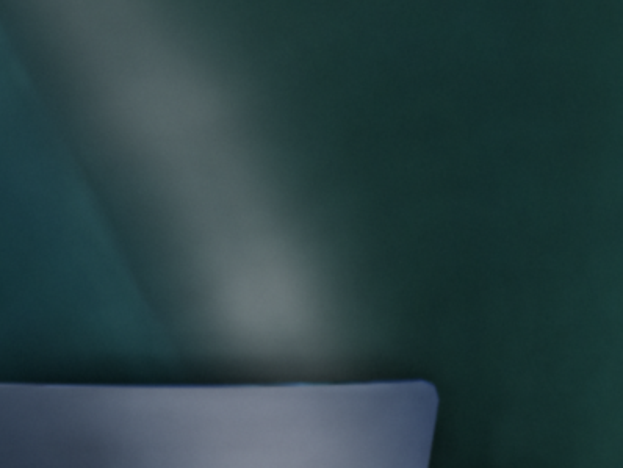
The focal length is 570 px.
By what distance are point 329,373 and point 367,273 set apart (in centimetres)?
1.5

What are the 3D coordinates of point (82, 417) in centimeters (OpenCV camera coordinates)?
(-2.8, 2.3, 6.5)

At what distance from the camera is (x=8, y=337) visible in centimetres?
6.5

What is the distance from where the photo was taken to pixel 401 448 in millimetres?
74

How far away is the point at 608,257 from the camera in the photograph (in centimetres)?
7.9

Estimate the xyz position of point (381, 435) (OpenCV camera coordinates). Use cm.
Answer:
(1.0, 2.7, 7.3)

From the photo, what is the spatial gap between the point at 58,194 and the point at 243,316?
0.027 meters

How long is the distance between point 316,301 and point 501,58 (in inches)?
1.53

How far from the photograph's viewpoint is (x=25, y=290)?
0.064m

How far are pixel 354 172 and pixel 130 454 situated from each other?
0.148ft

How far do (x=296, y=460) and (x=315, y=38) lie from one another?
0.053 meters

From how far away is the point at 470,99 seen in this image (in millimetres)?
69

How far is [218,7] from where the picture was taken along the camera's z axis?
60 millimetres

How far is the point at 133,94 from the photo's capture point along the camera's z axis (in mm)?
61

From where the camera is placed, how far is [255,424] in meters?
0.070

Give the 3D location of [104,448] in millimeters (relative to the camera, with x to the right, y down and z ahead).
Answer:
(-26, 27, 66)

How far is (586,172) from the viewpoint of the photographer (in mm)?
74
